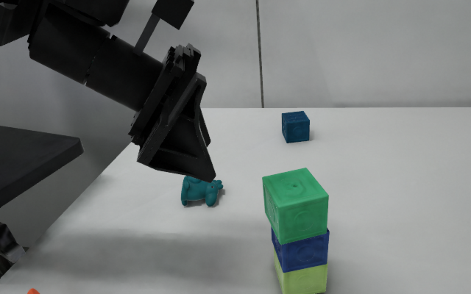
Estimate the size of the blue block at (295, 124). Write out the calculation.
Actual span ≈ 7.4 cm
Endpoints: (295, 111), (295, 142)
Span in pixels = 142 − 111 = 31 px
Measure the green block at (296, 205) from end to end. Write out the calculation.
Actual span ≈ 7.3 cm
Endpoints: (289, 171), (304, 238)
Span in pixels = √((304 − 289)² + (238 − 171)²) = 69 px
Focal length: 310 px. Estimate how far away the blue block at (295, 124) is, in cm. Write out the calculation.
Distance from the camera = focal length × actual span / span in pixels = 310 × 7.4 / 31 = 74.0 cm
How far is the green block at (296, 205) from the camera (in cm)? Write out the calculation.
Distance from the camera = focal length × actual span / span in pixels = 310 × 7.3 / 69 = 32.8 cm
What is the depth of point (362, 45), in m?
0.779
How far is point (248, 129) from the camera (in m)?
0.804
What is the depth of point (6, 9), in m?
0.244
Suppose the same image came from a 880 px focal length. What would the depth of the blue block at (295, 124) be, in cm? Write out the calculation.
Distance from the camera = focal length × actual span / span in pixels = 880 × 7.4 / 31 = 210.1 cm
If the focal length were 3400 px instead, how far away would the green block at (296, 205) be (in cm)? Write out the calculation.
Distance from the camera = focal length × actual span / span in pixels = 3400 × 7.3 / 69 = 359.7 cm
